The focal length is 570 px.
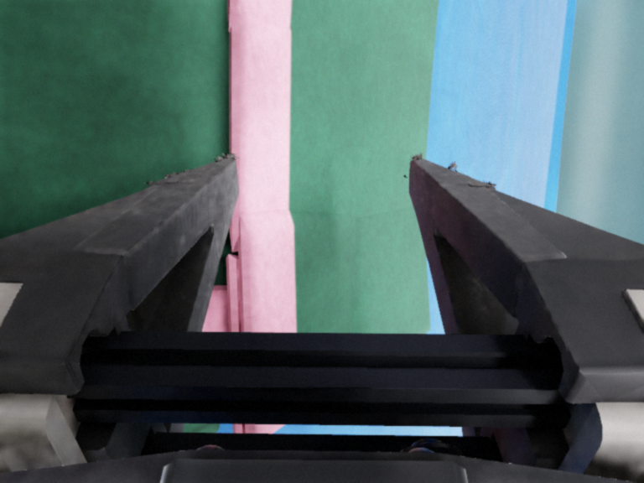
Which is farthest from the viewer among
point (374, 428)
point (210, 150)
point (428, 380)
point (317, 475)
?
point (374, 428)

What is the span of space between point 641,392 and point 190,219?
0.281ft

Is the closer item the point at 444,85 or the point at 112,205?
the point at 112,205

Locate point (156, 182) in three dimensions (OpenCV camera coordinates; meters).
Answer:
(-0.037, -0.013, 0.127)

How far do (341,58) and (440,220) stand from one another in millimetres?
111

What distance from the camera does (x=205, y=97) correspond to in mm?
167

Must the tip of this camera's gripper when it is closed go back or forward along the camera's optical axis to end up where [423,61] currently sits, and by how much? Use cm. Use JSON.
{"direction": "forward", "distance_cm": 12.0}

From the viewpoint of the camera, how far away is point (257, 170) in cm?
18.1

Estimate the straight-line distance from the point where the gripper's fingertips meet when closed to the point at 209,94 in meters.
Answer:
0.043

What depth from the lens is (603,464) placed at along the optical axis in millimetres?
76

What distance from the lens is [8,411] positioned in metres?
0.075

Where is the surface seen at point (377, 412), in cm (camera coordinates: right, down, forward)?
(0.8, 2.6, 8.5)

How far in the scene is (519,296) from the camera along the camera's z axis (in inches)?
3.47

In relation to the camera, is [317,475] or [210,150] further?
[210,150]

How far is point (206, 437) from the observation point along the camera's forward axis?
0.107 meters

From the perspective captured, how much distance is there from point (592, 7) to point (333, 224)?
0.481 meters

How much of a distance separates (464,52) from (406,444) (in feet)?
0.962

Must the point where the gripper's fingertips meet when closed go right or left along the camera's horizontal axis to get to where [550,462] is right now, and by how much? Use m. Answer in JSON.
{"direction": "right", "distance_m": 0.034}

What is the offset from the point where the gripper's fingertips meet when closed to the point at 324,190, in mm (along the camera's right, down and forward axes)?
(1, 0, 58)

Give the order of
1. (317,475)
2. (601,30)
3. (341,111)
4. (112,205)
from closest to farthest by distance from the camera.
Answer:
(317,475), (112,205), (341,111), (601,30)

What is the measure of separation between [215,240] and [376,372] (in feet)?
0.231

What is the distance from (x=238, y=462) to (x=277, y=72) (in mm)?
153

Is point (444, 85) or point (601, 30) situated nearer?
point (444, 85)

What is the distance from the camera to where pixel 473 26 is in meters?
0.353

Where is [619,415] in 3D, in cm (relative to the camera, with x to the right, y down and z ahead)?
(3.8, 2.2, 7.3)

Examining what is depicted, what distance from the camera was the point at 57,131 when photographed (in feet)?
0.428

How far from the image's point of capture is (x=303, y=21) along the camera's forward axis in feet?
0.638
